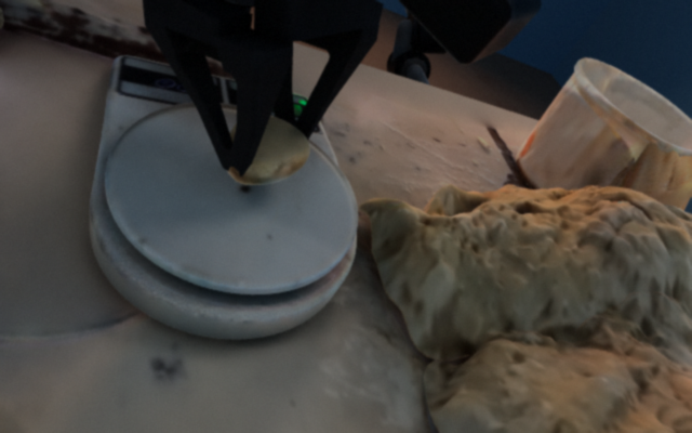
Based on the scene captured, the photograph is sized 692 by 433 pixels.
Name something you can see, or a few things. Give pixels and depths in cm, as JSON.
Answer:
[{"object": "dough log", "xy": [516, 248], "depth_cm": 30.0}]

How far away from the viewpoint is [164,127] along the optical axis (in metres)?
0.267

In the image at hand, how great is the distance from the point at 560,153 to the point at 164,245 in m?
0.383

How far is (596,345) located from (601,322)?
0.70 inches

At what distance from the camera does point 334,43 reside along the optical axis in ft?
0.728

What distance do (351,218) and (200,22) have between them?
14.5cm

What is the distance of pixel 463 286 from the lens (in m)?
0.281

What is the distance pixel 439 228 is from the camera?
295 mm

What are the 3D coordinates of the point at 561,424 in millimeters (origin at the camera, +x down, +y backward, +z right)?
(104, -226, 108)

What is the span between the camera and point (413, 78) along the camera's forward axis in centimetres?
67.4

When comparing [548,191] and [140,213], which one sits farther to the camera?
[548,191]

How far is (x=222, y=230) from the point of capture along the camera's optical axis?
0.772ft

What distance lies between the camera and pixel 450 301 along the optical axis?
0.278m

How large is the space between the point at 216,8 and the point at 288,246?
12.1 cm

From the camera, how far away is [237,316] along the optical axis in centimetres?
22.3

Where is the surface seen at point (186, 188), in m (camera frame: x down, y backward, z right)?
(-0.015, -0.244, -0.086)

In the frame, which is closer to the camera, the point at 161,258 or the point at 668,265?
the point at 161,258

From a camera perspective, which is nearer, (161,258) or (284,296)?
(161,258)
